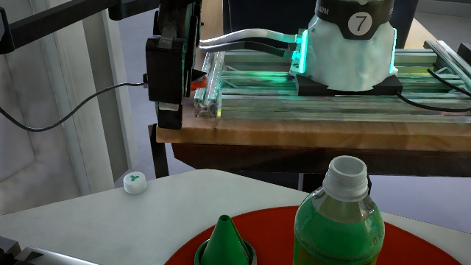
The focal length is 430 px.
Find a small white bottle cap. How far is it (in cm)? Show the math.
Pixel: (134, 179)
Edges: (123, 182), (145, 182)
Apparent size = 145 - 123 = 22 px
Actual size ≈ 3.0 cm
Distance from the camera = focal length × actual size / apparent size = 430 × 3.0 / 22 = 58.6 cm
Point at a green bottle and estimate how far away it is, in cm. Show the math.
Pixel: (350, 222)
Edges: (297, 210), (379, 210)
Apparent size = 379 - 297 = 82 px
Actual size ≈ 6.0 cm
Distance from the camera = focal length × actual size / apparent size = 430 × 6.0 / 82 = 31.5 cm
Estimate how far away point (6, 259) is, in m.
0.121
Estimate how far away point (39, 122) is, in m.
1.394
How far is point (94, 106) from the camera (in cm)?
150.2
